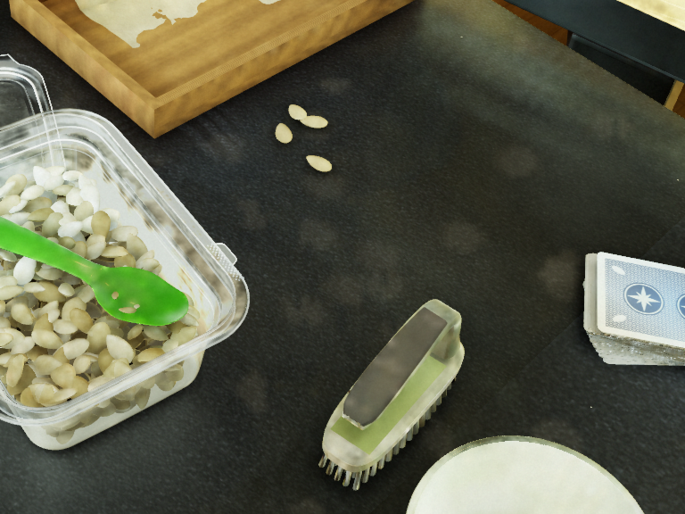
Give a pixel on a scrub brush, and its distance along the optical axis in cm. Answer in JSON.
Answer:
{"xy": [408, 393], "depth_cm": 56.3}

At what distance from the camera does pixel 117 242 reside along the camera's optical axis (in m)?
0.618

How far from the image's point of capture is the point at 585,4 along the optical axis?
0.884 metres

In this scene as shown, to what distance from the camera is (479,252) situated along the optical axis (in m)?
0.676

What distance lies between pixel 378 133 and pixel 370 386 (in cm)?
25.9

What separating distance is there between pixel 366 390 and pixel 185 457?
0.105m

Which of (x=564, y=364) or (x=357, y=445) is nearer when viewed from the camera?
(x=357, y=445)

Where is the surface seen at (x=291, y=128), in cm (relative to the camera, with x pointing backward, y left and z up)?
(-73.0, 3.5, 8.7)

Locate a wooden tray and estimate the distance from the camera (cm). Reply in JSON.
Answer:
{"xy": [117, 94], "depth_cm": 71.4}

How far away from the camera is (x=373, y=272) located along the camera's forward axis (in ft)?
2.147

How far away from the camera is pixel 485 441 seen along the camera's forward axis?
0.504 m

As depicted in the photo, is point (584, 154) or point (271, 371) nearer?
point (271, 371)

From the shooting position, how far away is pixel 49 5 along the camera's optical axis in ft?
2.534

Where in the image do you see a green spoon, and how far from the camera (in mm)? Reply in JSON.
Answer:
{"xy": [134, 288], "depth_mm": 565}

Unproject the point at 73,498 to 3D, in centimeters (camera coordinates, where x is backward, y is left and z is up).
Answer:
(-53.4, 13.2, -11.9)

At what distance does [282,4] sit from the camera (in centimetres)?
80.6

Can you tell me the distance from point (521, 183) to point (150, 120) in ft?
0.810

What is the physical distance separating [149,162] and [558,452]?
1.077 ft

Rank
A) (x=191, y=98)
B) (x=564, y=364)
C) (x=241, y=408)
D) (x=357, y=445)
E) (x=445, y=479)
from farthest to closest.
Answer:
(x=191, y=98)
(x=564, y=364)
(x=241, y=408)
(x=357, y=445)
(x=445, y=479)

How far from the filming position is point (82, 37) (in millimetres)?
727
